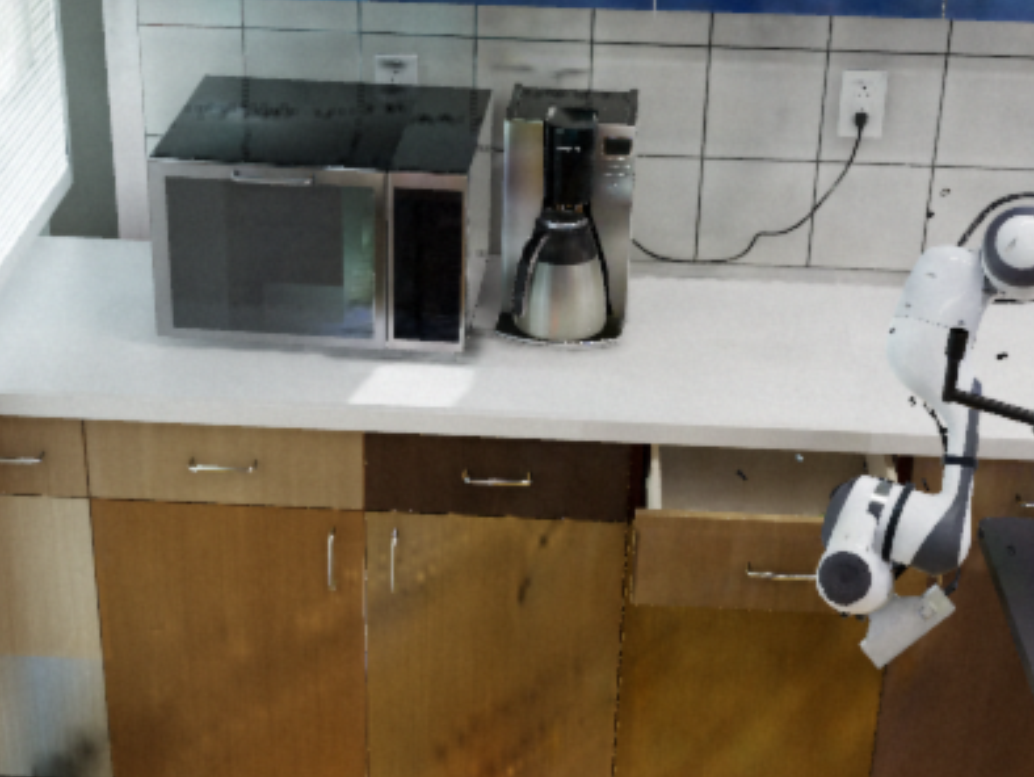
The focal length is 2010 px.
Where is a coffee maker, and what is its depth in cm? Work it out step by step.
Position in the image: (594, 153)
Edge pixels: (501, 213), (632, 220)
Size in pixels = sqrt((632 - 501)^2 + (220 - 213)^2) = 131 px
True size: about 21.4 cm
Depth = focal length * true size / size in pixels = 2010 * 21.4 / 131 = 328.4 cm
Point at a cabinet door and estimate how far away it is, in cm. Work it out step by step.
Position in the image: (208, 694)
Edge pixels: (102, 644), (364, 644)
Size in pixels = 364 - 102 = 262 px
True size: about 44.2 cm
Depth = focal length * true size / size in pixels = 2010 * 44.2 / 262 = 339.1 cm
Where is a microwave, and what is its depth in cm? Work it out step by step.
Position in the image: (316, 253)
Edge pixels: (152, 247), (385, 259)
Size in pixels = sqrt((385 - 152)^2 + (259 - 247)^2) = 233 px
True size: about 37.4 cm
Depth = focal length * true size / size in pixels = 2010 * 37.4 / 233 = 322.6 cm
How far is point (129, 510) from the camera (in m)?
3.242
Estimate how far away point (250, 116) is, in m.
3.307
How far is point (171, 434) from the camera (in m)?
3.172
